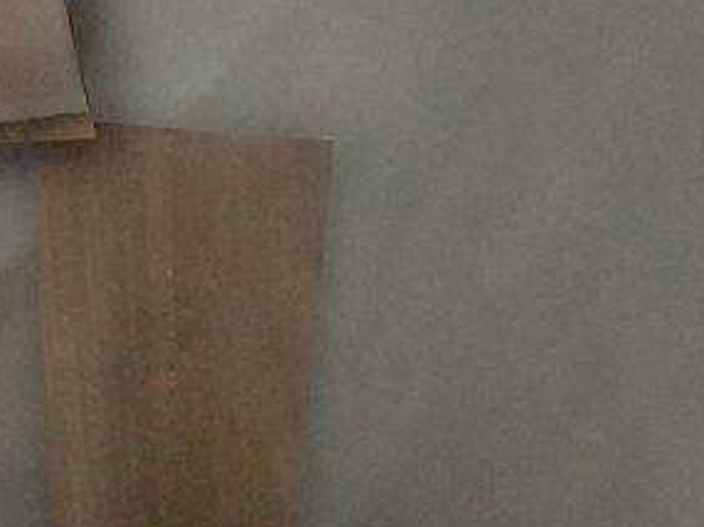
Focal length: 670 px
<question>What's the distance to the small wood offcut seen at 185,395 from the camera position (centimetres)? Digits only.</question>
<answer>13</answer>
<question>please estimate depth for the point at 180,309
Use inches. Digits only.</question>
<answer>5</answer>
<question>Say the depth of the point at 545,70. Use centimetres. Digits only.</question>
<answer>15</answer>
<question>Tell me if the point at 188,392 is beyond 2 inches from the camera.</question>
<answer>Yes.</answer>
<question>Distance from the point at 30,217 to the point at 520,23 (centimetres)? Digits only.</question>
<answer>10</answer>
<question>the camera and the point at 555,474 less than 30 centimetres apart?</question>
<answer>Yes.</answer>
